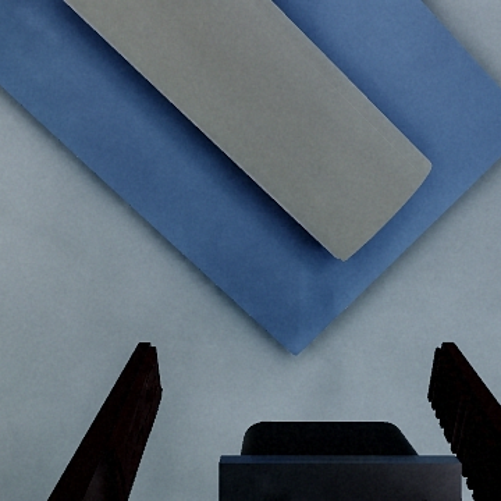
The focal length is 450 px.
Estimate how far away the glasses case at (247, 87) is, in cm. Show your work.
Physical size ≈ 5.3 cm
Opposite edges: (204, 133), (301, 31)
Apparent size = sqrt((301 - 204)^2 + (133 - 31)^2) = 141 px
Depth = focal length * physical size / apparent size = 450 * 5.3 / 141 = 16.9 cm
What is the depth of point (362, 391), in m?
0.23
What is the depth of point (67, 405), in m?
0.23
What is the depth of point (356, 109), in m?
0.17
